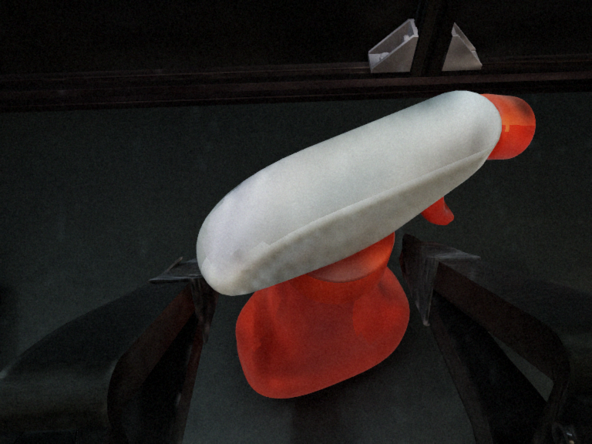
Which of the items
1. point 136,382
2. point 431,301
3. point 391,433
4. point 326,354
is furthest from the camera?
point 391,433

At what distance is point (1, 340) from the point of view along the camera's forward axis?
22.7 cm

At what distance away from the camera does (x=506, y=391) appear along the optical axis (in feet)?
0.347

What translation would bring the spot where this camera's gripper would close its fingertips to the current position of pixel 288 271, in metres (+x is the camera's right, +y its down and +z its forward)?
(-0.007, 0.003, -0.033)

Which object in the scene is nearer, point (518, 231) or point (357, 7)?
point (518, 231)

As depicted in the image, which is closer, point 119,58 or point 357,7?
point 357,7

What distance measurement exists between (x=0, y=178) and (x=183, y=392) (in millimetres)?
252

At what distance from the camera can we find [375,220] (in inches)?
4.40

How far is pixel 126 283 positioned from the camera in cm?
24.3

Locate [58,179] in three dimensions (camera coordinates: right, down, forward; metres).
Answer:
(-0.155, -0.028, 0.285)

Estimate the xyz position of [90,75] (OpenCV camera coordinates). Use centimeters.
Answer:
(-14.8, -10.5, 31.2)

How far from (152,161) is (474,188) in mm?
211

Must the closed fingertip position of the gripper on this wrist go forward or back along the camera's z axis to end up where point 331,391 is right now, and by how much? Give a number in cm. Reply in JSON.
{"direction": "forward", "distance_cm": 6.0}

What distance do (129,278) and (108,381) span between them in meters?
0.185

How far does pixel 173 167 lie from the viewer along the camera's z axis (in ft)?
0.946

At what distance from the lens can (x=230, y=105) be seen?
1.050 ft

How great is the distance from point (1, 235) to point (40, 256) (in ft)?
0.104

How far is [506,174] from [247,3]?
20.2 centimetres

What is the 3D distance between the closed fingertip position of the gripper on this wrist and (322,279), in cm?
2.8

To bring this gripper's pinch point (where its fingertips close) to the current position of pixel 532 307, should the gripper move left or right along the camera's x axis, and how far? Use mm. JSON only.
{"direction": "right", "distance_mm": 41}

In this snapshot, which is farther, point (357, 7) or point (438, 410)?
point (357, 7)

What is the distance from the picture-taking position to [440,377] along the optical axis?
21.3 centimetres

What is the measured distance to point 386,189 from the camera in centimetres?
10.4

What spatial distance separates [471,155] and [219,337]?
0.540ft

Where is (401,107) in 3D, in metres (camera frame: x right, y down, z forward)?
(0.077, -0.083, 0.316)

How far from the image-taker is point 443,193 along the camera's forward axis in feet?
0.374

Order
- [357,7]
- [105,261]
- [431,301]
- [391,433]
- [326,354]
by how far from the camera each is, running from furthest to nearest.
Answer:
[357,7] > [105,261] > [391,433] > [326,354] > [431,301]
